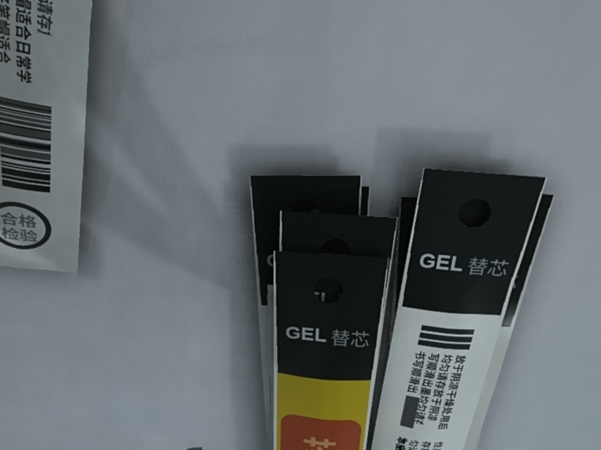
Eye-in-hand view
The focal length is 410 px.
Q1. What's the camera depth reading for pixel (187, 57) in centimeters? Return JSON.
A1. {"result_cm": 9.6}

Q2. If you measured straight from the white refill packet @ (451, 324) to the yellow black refill packet @ (333, 354) with a ruler, what would you get in centimeters? Return JSON.
A2. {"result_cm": 3.0}

Q3. If I'm looking through this camera, how far away is the yellow black refill packet @ (333, 354) in centimeters? Return JSON.
A3. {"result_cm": 10.3}

Q4. Estimate depth: pixel (215, 39). [centimeters] Return JSON.
A4. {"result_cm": 9.5}

Q5. What's the camera's distance to the white refill packet @ (451, 324) in centimeters? Return JSON.
A5. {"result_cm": 10.3}

